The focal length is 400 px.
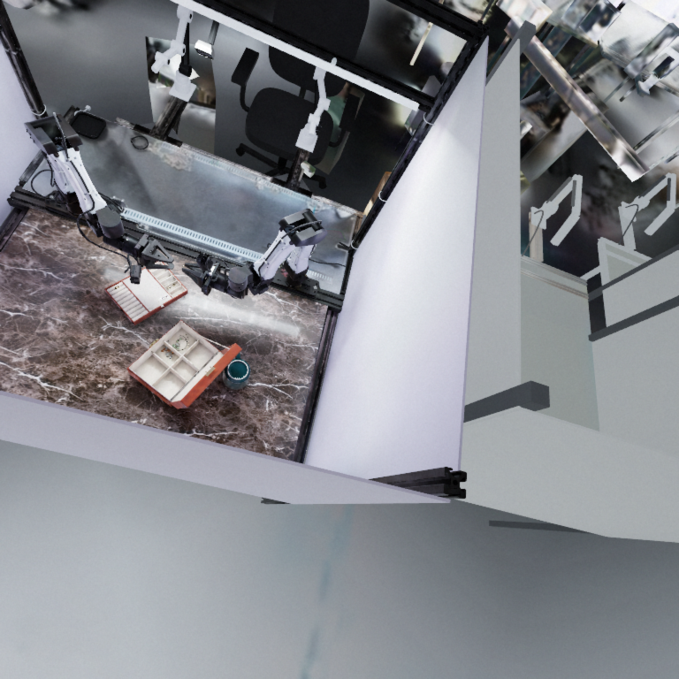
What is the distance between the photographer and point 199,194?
5.323 ft

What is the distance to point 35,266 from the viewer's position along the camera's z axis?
133.6cm

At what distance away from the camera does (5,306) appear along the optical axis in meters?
1.266

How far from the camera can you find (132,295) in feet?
4.503

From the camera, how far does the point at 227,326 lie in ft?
4.792

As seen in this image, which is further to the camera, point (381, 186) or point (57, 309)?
point (381, 186)

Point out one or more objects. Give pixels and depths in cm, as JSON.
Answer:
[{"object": "brown jewelry box", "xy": [172, 381], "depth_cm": 132.8}, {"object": "jewelry tray", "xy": [141, 301], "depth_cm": 137.6}]

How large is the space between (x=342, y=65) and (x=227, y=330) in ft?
2.933

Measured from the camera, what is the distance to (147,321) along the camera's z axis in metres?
1.381

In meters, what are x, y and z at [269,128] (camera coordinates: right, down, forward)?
(-0.393, -1.179, 2.247)

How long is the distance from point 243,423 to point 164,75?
1.563 m

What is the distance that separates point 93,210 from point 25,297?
15.39 inches

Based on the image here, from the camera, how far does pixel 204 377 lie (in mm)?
1153

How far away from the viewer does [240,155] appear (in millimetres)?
2712

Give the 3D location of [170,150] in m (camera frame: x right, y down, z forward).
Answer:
(-0.698, -0.778, 1.657)

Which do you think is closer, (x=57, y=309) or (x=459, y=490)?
(x=459, y=490)

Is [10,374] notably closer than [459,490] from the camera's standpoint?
No

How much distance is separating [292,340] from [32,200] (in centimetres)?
103.3
